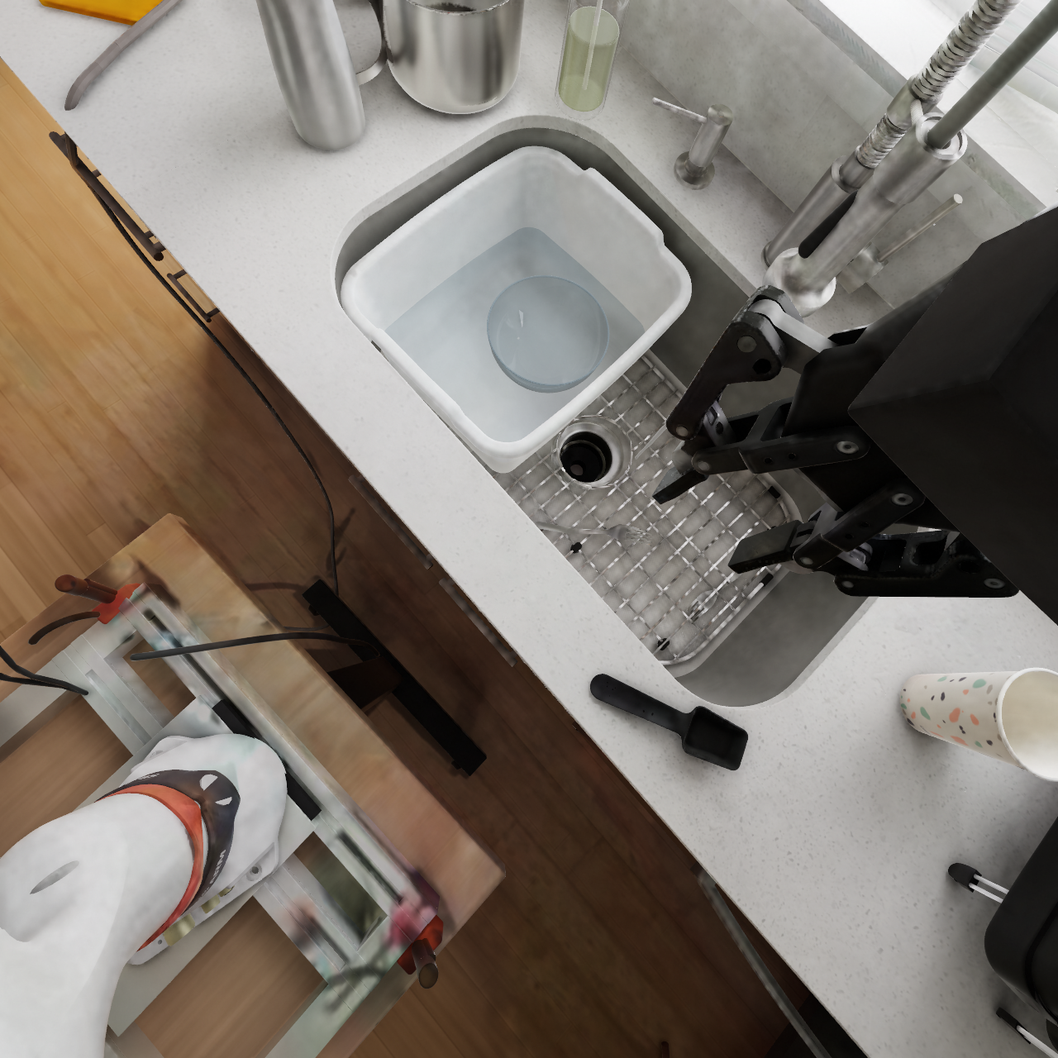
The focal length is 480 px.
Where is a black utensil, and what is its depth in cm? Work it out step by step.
Location: (715, 733)
Opposite edges: (598, 674), (742, 757)
Size in the image = √((742 − 598)² + (757 − 674)²) = 166 px
Physical size ≈ 15.0 cm
Depth = focal length × physical size / size in the image = 480 × 15.0 / 166 = 43.4 cm
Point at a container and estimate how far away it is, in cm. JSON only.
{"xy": [570, 314], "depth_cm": 70.8}
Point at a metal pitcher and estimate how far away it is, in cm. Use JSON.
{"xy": [311, 106], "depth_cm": 51.3}
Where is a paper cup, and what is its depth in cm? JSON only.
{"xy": [1022, 736], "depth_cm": 44.1}
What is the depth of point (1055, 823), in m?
0.430
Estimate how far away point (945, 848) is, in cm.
47.5
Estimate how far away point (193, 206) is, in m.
0.531
